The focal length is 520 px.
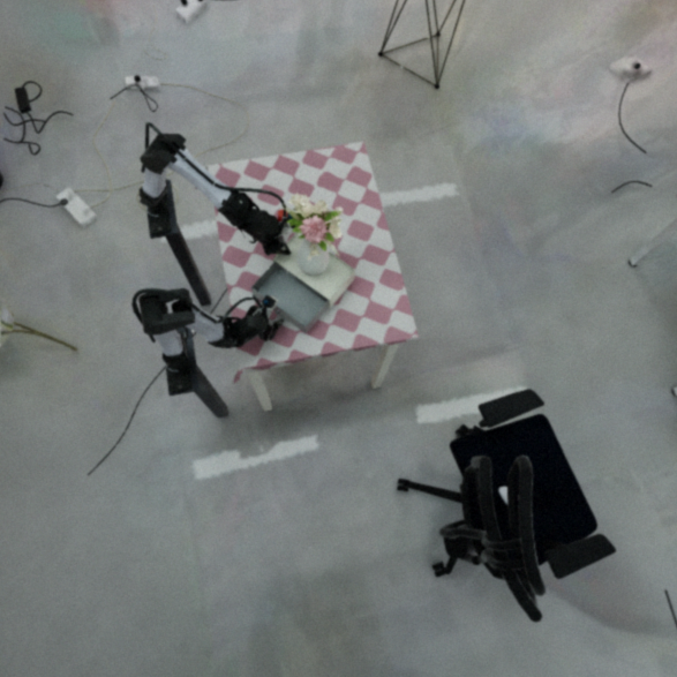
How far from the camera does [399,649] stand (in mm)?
2094

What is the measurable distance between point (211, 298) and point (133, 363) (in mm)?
491

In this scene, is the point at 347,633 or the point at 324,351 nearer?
the point at 324,351

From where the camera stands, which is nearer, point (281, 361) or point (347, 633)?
point (281, 361)

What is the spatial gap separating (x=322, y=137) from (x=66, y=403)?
1940 mm

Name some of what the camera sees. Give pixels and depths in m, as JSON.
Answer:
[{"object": "office chair", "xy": [551, 521], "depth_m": 1.831}]

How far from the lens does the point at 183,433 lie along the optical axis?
238.4 cm

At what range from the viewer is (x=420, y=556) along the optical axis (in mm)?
2229

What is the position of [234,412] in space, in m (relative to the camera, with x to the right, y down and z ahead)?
(-0.488, 0.349, 2.427)

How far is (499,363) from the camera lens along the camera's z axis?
8.410ft

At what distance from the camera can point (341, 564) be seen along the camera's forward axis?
2206 millimetres

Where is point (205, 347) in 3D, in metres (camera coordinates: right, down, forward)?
(-0.645, 0.047, 2.534)

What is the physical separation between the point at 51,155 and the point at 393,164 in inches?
72.91

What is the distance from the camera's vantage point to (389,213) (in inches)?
111.92

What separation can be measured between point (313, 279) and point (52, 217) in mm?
1765

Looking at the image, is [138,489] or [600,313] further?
[600,313]

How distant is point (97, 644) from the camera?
6.783 feet

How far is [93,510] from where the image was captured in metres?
2.251
